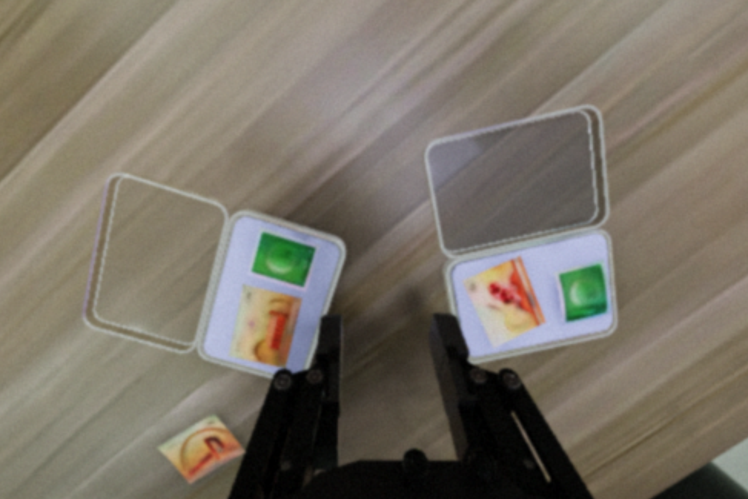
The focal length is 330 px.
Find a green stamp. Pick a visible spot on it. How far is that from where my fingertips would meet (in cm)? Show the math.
Where the fingertips would meet: pixel (387, 329), depth: about 13.3 cm
Green stamp: pixel (275, 260), depth: about 15.9 cm
Ahead = object depth - fingertip depth = 15.9 - 13.3 = 2.6 cm
Right of the fingertips: about -5.1 cm
Down from the fingertips: about -2.5 cm
Straight-line distance = sqrt(ahead^2 + right^2 + down^2) = sqrt(2.6^2 + (-5.1)^2 + (-2.5)^2) = 6.2 cm
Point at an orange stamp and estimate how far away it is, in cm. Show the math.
Pixel: (274, 313)
Opposite edges: (236, 320), (293, 333)
Span in pixels = sqrt((293 - 236)^2 + (333 - 320)^2) = 58 px
True span: about 2.9 cm
Depth = focal length * true span / span in pixels = 330 * 2.9 / 58 = 16.5 cm
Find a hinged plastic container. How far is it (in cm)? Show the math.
Pixel: (180, 292)
Opposite edges: (188, 352), (229, 207)
Span in pixels = sqrt((229 - 188)^2 + (352 - 207)^2) = 151 px
True span: about 7.8 cm
Depth = focal length * true span / span in pixels = 330 * 7.8 / 151 = 17.0 cm
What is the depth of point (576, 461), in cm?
19.4
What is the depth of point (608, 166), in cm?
16.1
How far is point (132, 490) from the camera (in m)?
0.19
